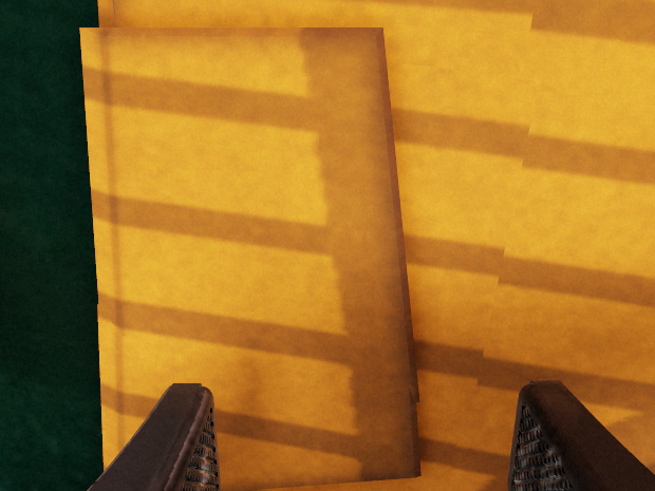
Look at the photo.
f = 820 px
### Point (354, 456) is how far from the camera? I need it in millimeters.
The depth is 194 mm.

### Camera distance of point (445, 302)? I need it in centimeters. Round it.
Maybe 18 cm.

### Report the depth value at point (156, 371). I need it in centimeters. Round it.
Its depth is about 19 cm.

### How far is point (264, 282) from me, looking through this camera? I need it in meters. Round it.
The depth is 0.18 m.

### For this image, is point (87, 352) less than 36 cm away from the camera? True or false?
True

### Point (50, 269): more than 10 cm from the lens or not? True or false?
True

